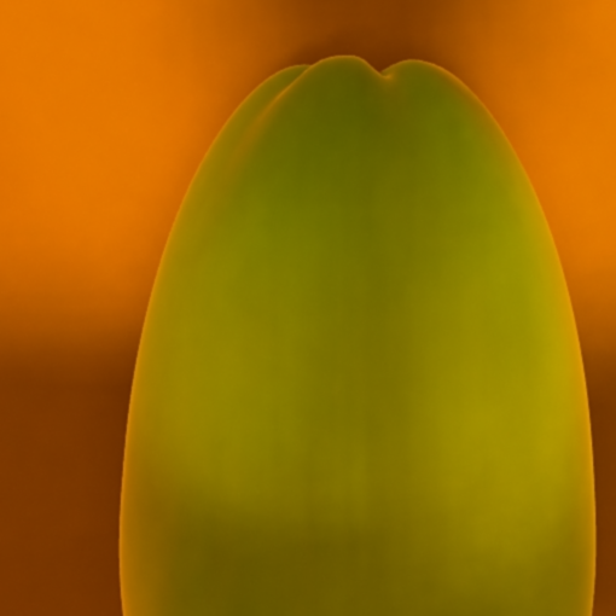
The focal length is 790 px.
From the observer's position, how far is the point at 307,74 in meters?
0.090

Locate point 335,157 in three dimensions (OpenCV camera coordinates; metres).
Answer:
(0.003, -0.015, 0.082)

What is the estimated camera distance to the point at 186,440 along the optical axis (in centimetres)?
8.4

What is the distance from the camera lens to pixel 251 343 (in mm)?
80

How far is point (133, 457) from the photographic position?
3.71 inches

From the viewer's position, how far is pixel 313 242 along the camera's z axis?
8.0 centimetres

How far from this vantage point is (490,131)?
3.52 inches

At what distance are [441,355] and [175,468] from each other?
0.101 feet

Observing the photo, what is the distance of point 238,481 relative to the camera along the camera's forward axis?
80mm

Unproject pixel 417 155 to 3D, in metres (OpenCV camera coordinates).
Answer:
(0.012, -0.016, 0.084)

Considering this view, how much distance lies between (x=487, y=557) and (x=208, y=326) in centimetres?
3.7

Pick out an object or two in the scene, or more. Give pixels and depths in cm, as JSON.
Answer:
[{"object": "papaya", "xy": [319, 475], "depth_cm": 7.7}]

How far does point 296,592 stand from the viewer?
0.078 m
